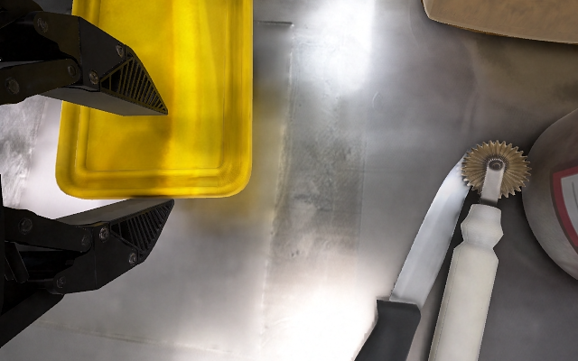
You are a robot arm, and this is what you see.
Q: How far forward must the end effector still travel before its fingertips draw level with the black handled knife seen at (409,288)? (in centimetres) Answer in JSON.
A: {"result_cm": 4.3}
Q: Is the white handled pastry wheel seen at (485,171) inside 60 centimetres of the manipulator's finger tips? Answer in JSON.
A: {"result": true}
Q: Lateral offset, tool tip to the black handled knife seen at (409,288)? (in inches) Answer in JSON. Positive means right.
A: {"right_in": 6.6}
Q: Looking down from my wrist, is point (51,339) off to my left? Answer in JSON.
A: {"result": true}
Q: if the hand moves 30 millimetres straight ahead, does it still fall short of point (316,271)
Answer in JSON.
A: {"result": true}
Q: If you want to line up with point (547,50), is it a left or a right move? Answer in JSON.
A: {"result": "right"}
